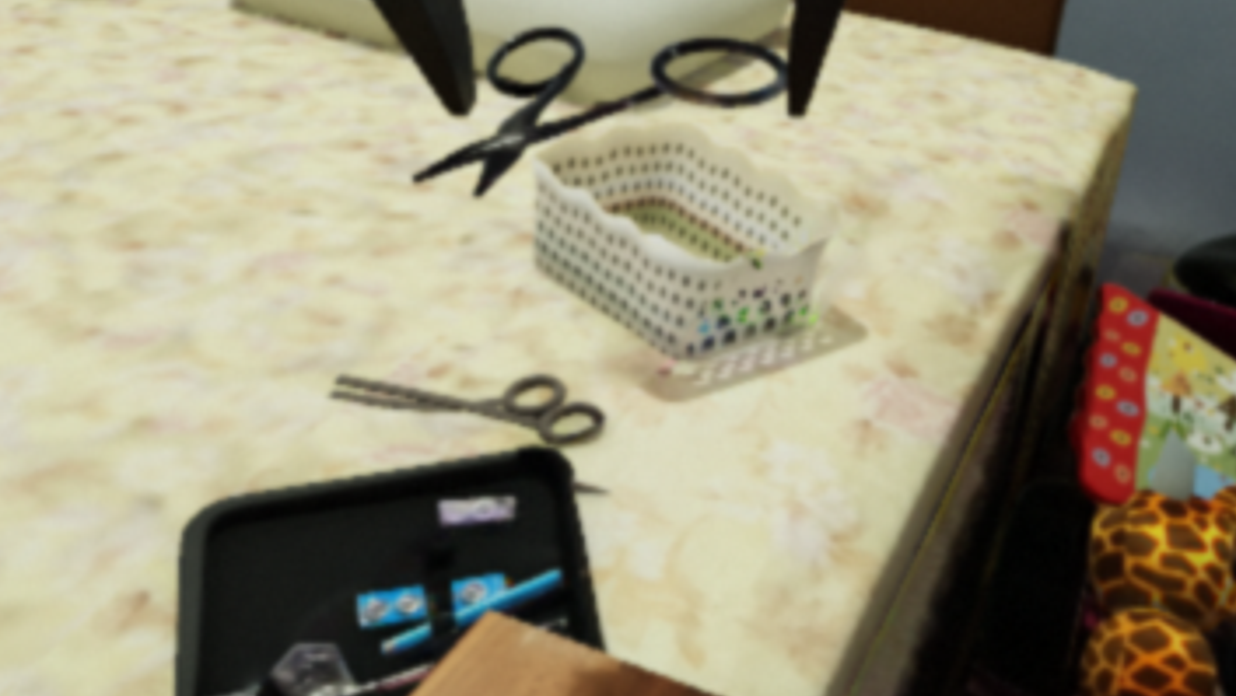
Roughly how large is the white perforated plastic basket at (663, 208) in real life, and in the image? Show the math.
True size: about 20.9 cm
Opposite edges: (532, 158), (810, 311)
Apparent size = sqrt((810 - 532)^2 + (311 - 158)^2) = 317 px
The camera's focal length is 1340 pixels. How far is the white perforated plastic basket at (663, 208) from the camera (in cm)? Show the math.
Distance = focal length * true size / apparent size = 1340 * 20.9 / 317 = 88.3 cm
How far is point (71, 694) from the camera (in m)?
0.574
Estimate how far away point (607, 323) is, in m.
0.867
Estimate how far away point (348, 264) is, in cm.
91.2
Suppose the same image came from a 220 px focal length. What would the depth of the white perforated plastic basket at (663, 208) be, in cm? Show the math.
Distance = focal length * true size / apparent size = 220 * 20.9 / 317 = 14.5 cm
